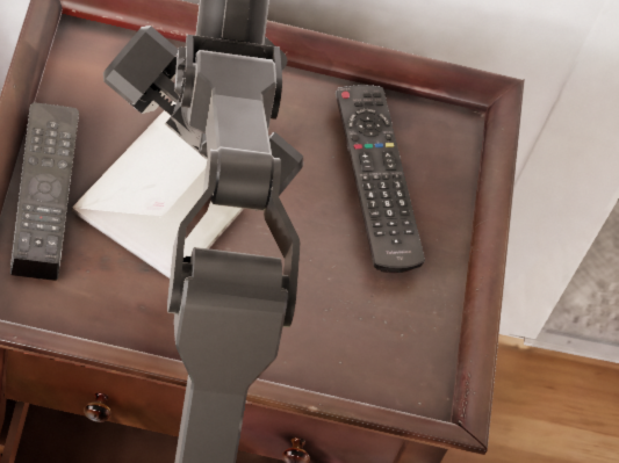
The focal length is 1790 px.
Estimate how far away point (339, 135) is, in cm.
178.1
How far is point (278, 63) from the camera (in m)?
1.419
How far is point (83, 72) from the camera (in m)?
1.773
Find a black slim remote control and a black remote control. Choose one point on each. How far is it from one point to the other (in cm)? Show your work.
Black slim remote control: at (50, 204), depth ≈ 165.9 cm
Black remote control: at (398, 239), depth ≈ 169.2 cm
Gap in the image plane ≈ 32.7 cm
Depth gap = 169.2 − 165.9 = 3.3 cm
Total distance = √(gap in the image plane² + depth gap²) = √(32.7² + 3.3²) = 32.9 cm
